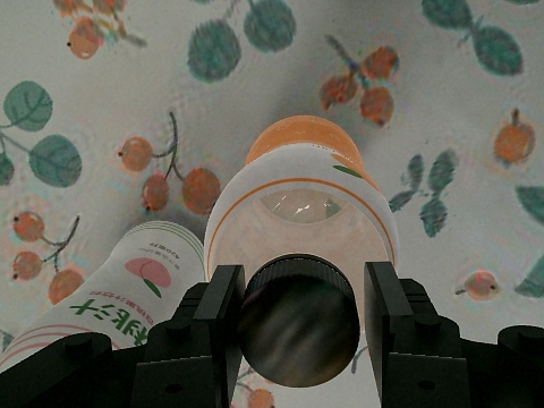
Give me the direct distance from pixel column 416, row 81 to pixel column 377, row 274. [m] Roughly 0.244 meters
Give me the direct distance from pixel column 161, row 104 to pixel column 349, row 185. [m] Roughly 0.226 meters
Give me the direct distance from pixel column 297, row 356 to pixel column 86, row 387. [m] Roughly 0.053 meters
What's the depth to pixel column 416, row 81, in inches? Roughly 14.2 inches
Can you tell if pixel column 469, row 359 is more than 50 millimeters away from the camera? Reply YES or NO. YES
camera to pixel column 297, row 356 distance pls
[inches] Roughly 5.6 inches
